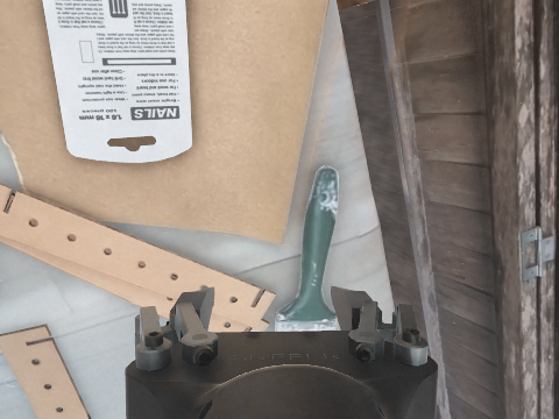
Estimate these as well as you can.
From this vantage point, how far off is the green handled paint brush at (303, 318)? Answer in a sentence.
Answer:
The distance between the lens and the green handled paint brush at (303, 318) is 29.8 centimeters.
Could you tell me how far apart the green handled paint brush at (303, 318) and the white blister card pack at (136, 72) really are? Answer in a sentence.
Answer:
The green handled paint brush at (303, 318) and the white blister card pack at (136, 72) are 20.5 centimeters apart.
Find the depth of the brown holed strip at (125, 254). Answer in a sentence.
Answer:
Looking through the camera, the brown holed strip at (125, 254) is about 26.4 centimeters away.
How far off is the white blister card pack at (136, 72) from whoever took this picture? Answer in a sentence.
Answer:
In camera coordinates, the white blister card pack at (136, 72) has a depth of 22.2 centimeters.
